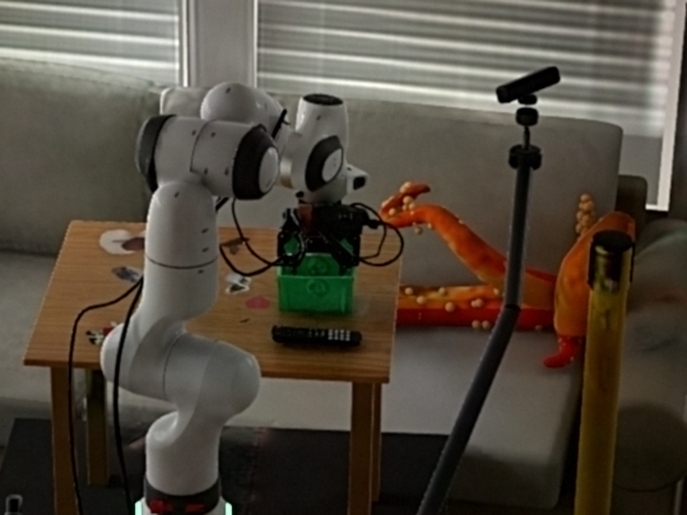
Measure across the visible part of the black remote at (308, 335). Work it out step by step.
True size ≈ 15.3 cm
Opposite edges: (270, 333), (361, 340)
Size in pixels = √((361 − 270)² + (340 − 333)²) = 91 px
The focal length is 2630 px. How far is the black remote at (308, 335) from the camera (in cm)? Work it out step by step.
Distance = focal length × true size ÷ size in pixels = 2630 × 15.3 ÷ 91 = 442.2 cm
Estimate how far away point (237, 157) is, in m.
3.854
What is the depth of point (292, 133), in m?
4.273
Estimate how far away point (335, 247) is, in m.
4.325
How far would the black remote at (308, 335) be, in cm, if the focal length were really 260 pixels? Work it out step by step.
Distance = focal length × true size ÷ size in pixels = 260 × 15.3 ÷ 91 = 43.7 cm
